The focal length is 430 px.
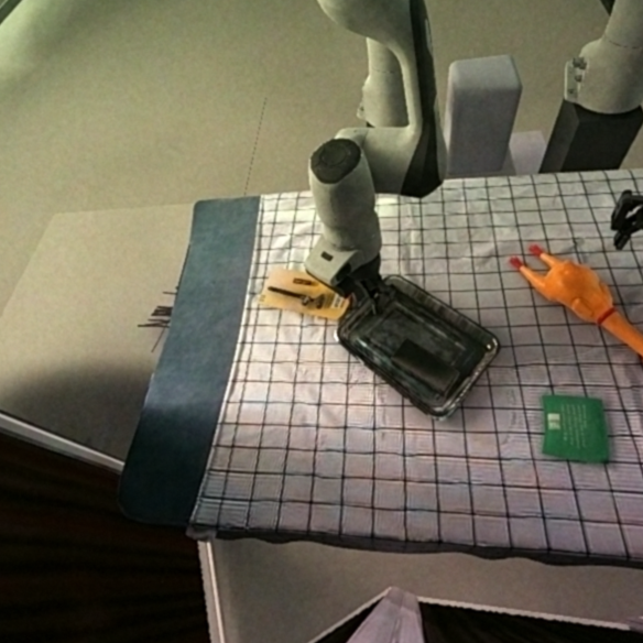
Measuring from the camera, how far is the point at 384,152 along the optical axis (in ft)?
1.928

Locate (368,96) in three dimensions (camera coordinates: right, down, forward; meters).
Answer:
(0.118, -0.555, 1.021)

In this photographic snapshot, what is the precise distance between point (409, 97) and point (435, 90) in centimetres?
3.9

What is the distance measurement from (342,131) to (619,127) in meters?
0.779

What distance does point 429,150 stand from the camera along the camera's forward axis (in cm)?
56.7

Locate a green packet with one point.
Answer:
(564, 425)

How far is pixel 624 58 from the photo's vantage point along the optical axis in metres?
0.864

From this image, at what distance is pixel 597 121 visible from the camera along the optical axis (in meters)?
0.976

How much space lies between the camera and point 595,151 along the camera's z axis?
1.047 metres

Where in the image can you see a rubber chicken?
(566, 282)

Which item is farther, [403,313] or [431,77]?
[403,313]

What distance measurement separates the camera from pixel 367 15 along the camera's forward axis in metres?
0.499

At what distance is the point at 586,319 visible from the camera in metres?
0.729

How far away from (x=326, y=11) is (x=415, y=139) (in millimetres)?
197

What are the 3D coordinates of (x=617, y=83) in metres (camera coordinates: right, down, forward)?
(0.646, -0.521, 0.906)

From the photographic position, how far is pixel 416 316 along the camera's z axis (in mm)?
803

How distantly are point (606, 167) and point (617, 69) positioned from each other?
10.45 inches

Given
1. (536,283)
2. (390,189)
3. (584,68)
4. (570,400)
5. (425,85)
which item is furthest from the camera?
(584,68)

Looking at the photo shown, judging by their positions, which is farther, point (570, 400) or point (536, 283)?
point (536, 283)
